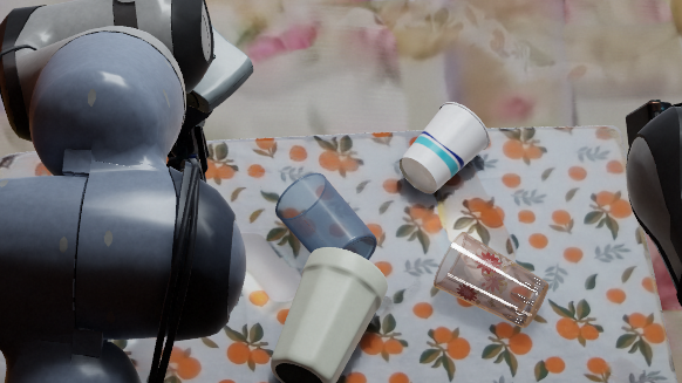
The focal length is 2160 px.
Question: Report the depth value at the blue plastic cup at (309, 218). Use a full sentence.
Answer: Measured from the camera, the blue plastic cup at (309, 218) is 2.3 meters away.

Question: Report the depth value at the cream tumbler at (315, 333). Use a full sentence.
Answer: Measured from the camera, the cream tumbler at (315, 333) is 2.2 meters away.

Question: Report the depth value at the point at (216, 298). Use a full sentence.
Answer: Measured from the camera, the point at (216, 298) is 1.4 meters away.

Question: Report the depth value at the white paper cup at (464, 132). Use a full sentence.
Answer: Measured from the camera, the white paper cup at (464, 132) is 2.4 meters away.

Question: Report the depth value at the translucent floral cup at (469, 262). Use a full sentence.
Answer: Measured from the camera, the translucent floral cup at (469, 262) is 2.2 meters away.

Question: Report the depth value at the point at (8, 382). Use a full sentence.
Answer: Measured from the camera, the point at (8, 382) is 1.4 meters away.

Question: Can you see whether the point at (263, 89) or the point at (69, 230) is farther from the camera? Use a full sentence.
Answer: In this photo, of the point at (263, 89) and the point at (69, 230), the more distant one is the point at (263, 89).

